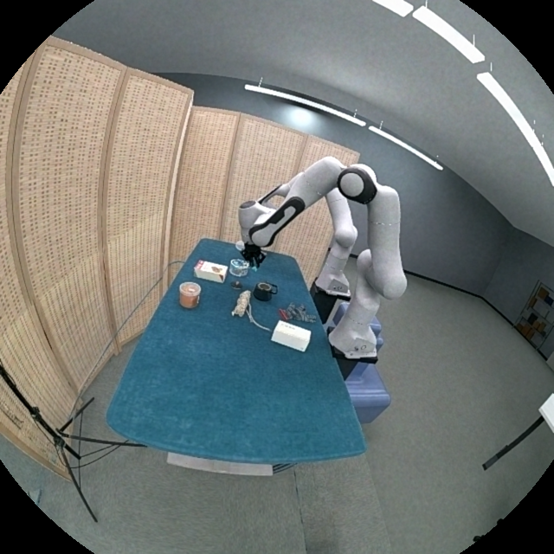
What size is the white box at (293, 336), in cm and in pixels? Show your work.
Physical size ≈ 13.3 cm
Endpoints: (274, 329), (308, 342)
Size in pixels = √((308 - 274)² + (342 - 329)²) = 36 px
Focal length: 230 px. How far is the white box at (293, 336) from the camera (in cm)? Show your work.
Depth = focal length · physical size / size in pixels = 230 · 13.3 / 36 = 85.0 cm
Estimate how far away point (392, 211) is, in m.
0.601
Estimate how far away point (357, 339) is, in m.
0.808
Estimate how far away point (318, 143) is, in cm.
170.7
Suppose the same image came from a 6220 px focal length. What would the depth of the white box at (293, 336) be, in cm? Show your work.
Depth = focal length · physical size / size in pixels = 6220 · 13.3 / 36 = 2297.9 cm
